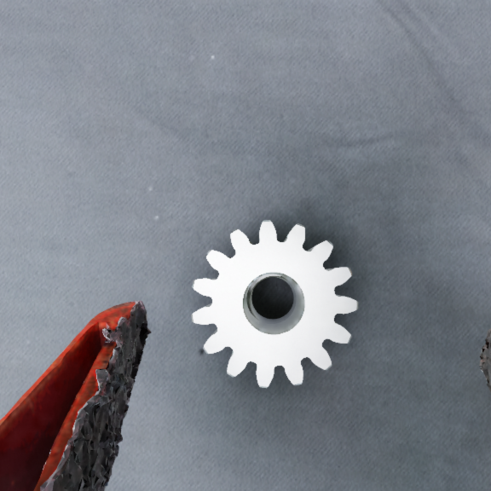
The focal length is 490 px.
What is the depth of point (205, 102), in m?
0.180
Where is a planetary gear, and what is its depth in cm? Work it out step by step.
Location: (263, 255)
Edge pixels: (212, 302), (357, 306)
Span in the image = sqrt((357 - 212)^2 + (306 - 302)^2) = 145 px
Real span: about 3.7 cm
Distance = focal length * real span / span in the image = 490 * 3.7 / 145 = 12.5 cm
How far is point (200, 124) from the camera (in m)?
0.179
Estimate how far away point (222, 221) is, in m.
0.177
